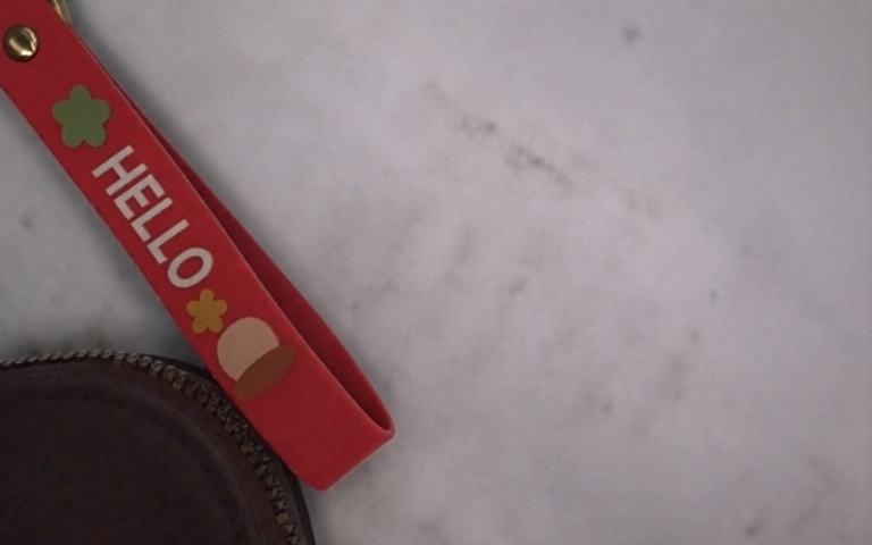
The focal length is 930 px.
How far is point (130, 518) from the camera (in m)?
0.157
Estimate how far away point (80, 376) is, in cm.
15.7
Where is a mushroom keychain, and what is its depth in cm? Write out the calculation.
Position in the image: (77, 126)
Endpoints: (137, 266), (221, 199)
Size in pixels = sqrt((221 - 137)^2 + (266 - 199)^2) = 107 px
Actual size ≈ 1.9 cm
Distance from the camera = focal length * actual size / size in pixels = 930 * 1.9 / 107 = 16.5 cm
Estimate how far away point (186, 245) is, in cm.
16.4
